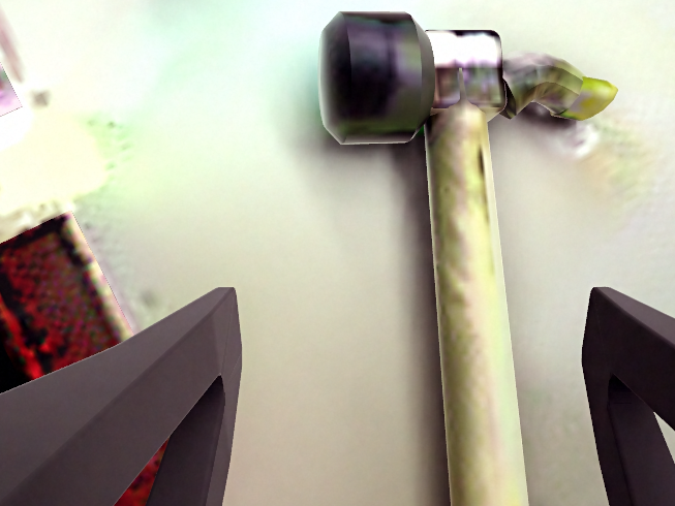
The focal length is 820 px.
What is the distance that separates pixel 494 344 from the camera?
0.205m

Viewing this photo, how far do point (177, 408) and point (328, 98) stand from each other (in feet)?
0.421

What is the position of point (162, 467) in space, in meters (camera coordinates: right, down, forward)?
(-0.023, 0.029, 0.112)

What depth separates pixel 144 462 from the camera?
84 millimetres

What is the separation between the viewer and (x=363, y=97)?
0.201 metres

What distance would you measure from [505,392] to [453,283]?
30 mm

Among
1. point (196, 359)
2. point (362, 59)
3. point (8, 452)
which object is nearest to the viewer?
point (8, 452)

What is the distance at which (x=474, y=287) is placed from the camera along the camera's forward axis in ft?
0.674

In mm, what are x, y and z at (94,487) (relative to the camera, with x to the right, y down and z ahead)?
(-21, 20, 72)

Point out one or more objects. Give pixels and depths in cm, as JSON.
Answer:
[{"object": "hammer", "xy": [385, 58], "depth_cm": 20.0}]

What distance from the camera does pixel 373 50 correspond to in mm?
200

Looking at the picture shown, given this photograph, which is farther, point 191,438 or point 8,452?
point 191,438

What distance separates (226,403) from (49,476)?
56 millimetres

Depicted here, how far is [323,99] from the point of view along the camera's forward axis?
0.707 feet

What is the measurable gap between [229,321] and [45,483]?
59 millimetres

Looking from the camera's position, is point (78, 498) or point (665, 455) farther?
point (665, 455)

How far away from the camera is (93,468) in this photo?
7.1 centimetres

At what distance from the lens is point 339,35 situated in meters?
0.202
